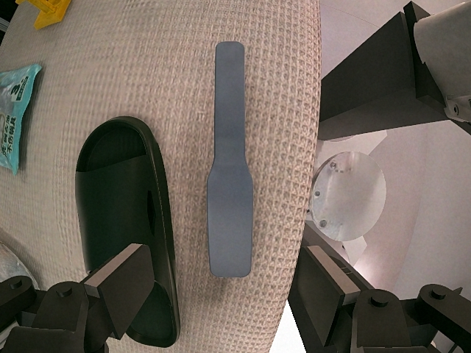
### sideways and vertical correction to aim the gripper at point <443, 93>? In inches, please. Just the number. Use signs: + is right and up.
(+11.1, +5.6)

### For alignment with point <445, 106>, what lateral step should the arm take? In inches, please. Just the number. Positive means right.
+11.3

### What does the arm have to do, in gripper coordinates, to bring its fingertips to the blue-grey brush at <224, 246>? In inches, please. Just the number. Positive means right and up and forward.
(-0.2, -1.1, +3.5)

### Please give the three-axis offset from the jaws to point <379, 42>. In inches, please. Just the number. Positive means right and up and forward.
(+10.1, +10.1, +7.6)

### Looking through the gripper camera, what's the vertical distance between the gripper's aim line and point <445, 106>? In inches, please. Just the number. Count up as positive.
+4.9

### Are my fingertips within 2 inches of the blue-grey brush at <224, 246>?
no

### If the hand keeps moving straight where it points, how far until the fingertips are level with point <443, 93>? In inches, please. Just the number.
3.8

